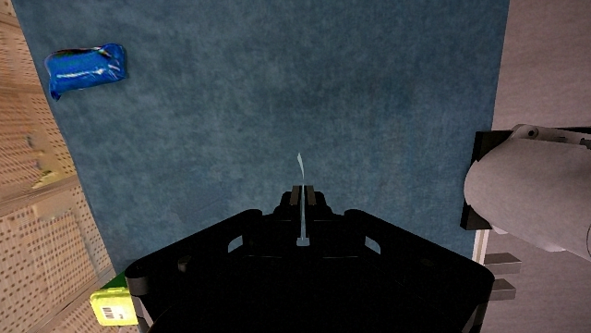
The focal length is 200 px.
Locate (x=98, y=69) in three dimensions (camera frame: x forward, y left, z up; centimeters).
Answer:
(29.7, 28.9, 14.1)

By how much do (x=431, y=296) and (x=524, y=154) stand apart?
0.352 meters

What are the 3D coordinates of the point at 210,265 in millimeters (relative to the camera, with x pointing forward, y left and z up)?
(86, 36, -42)

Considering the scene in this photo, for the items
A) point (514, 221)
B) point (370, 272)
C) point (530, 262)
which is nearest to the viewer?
point (370, 272)

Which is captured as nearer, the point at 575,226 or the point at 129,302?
the point at 575,226

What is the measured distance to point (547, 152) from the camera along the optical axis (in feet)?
0.863

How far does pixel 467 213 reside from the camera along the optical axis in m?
0.350

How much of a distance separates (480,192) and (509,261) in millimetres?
253

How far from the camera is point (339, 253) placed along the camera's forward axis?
6.9cm

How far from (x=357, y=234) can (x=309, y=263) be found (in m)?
0.039

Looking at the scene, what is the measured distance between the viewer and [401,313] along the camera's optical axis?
0.055 meters

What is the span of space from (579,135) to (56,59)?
30.81 inches

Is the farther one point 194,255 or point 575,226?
point 575,226

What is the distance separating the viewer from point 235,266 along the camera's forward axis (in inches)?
2.85

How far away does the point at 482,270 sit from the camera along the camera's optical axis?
0.221ft

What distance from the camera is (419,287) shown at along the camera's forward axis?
70 mm

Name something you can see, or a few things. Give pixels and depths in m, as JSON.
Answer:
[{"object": "green container", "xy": [118, 283], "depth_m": 0.363}, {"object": "blue shiny packet", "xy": [68, 66], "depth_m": 0.293}]

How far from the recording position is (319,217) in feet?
0.338
